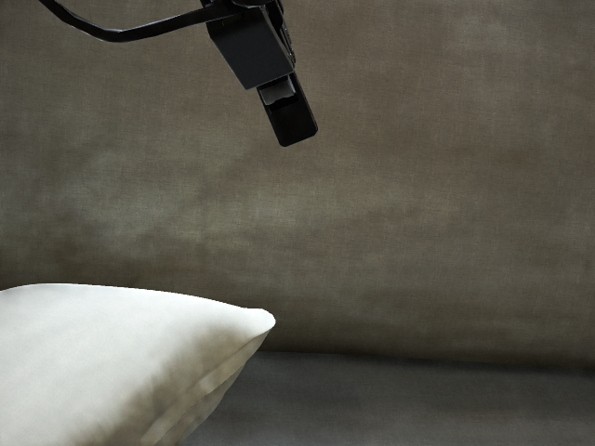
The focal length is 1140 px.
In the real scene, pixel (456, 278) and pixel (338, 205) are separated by 0.13 meters, point to point.
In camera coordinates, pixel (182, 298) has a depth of 0.83 meters.
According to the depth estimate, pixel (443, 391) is 1.01 meters from the camera.
